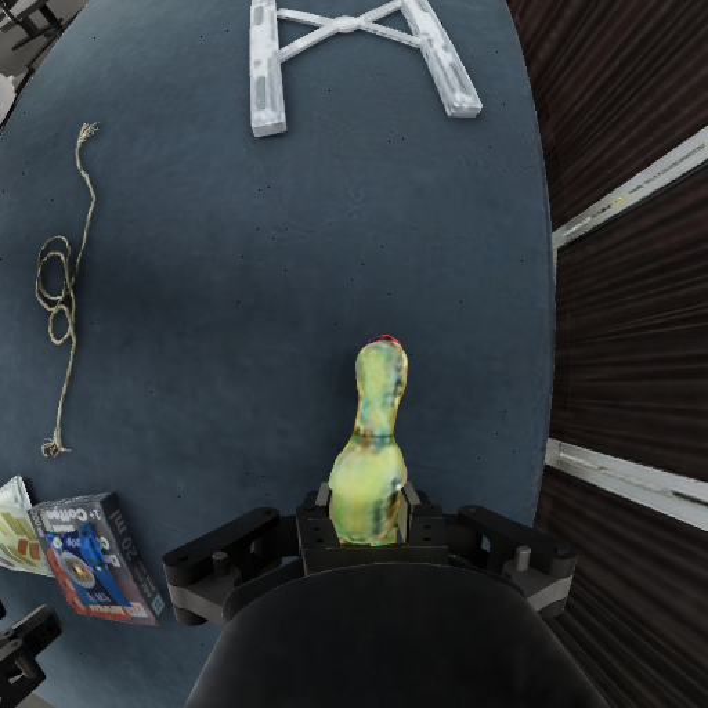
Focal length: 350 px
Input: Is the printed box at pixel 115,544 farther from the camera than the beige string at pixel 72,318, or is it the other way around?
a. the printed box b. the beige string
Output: b. the beige string
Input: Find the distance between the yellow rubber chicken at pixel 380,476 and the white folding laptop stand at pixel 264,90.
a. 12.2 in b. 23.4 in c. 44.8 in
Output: a. 12.2 in
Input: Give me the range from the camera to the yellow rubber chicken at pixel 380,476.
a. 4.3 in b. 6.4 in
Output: b. 6.4 in
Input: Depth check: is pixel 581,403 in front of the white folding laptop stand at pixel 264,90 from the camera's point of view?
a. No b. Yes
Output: a. No
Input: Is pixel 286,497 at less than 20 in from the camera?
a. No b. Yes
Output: b. Yes
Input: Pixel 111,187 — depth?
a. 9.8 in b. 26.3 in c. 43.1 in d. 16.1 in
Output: a. 9.8 in
